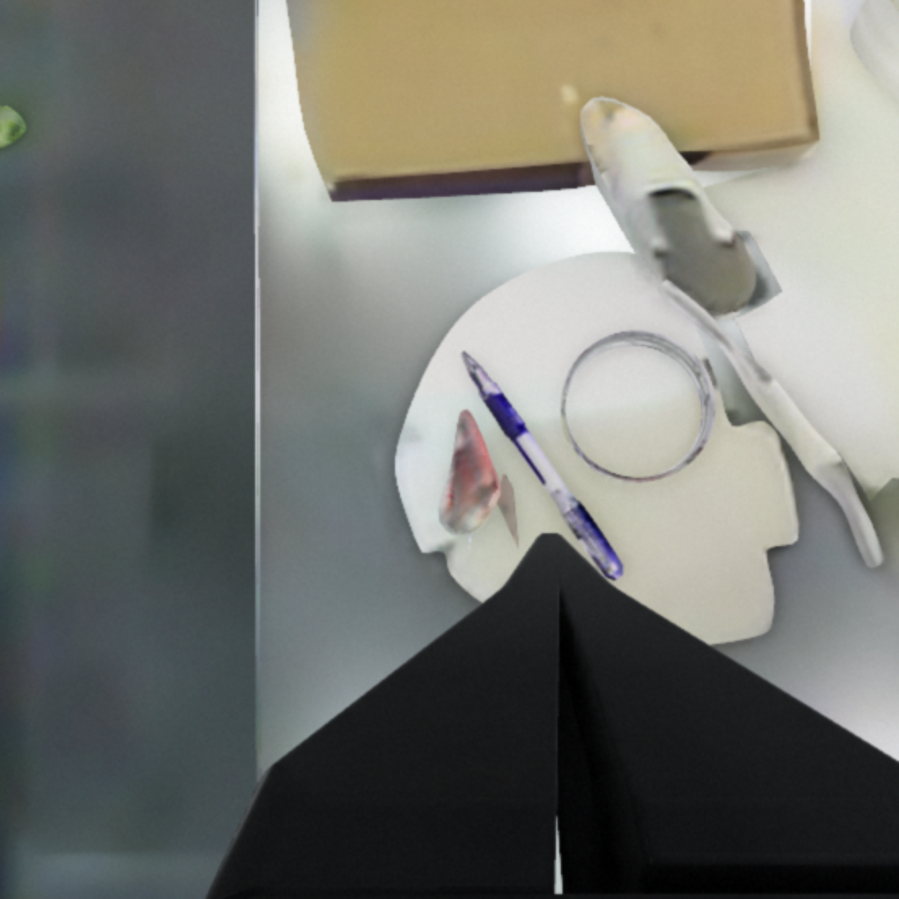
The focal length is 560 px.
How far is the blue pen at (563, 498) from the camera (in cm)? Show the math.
True span ≈ 15.1 cm
Opposite edges: (460, 352), (619, 577)
Span in the image = sqrt((619 - 460)^2 + (577 - 352)^2) = 276 px
Depth = focal length * true span / span in the image = 560 * 15.1 / 276 = 30.6 cm
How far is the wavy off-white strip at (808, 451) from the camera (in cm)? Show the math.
True span ≈ 16.7 cm
Opposite edges: (693, 300), (881, 547)
Span in the image = sqrt((881 - 693)^2 + (547 - 300)^2) = 310 px
Depth = focal length * true span / span in the image = 560 * 16.7 / 310 = 30.2 cm
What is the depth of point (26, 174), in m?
1.22
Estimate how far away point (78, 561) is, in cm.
110.7
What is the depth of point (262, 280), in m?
0.35
